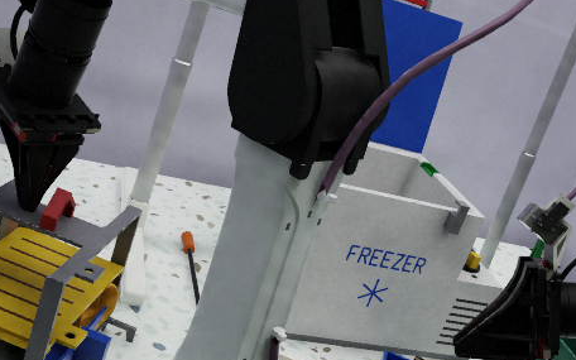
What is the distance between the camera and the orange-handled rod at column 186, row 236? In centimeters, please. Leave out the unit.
107.2
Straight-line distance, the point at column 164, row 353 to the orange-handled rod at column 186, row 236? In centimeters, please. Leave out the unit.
25.3
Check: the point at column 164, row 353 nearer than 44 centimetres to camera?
no
